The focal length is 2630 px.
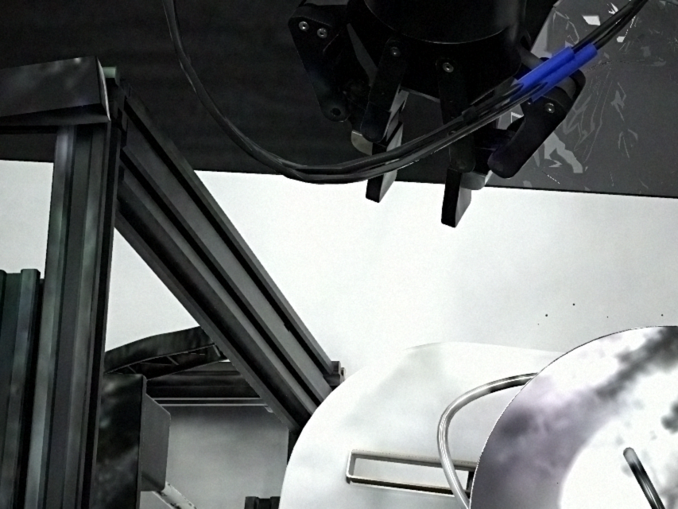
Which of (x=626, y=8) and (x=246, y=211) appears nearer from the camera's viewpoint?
(x=626, y=8)

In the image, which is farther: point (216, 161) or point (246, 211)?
point (216, 161)

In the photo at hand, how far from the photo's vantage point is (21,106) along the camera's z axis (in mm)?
984

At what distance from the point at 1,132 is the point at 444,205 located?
0.28 m

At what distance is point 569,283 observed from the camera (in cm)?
143.9

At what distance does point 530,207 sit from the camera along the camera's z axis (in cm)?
145.6

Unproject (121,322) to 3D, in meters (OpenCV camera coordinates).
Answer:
(-0.123, 0.038, 1.482)

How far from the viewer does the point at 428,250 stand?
1.46m

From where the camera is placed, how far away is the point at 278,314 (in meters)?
1.30

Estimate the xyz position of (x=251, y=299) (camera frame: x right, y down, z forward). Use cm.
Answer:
(-4.0, 2.1, 121.9)

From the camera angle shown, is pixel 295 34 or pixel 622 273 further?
pixel 622 273

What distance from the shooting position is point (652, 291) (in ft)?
4.69

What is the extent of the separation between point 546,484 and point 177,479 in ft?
2.14

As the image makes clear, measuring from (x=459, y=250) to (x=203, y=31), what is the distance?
107.5 centimetres

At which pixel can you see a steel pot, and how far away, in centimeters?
[462,399], 84.6 centimeters

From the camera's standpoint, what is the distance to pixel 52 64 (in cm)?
98.5

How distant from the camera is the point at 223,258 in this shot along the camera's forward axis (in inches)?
45.85

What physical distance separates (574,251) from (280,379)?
0.23 metres
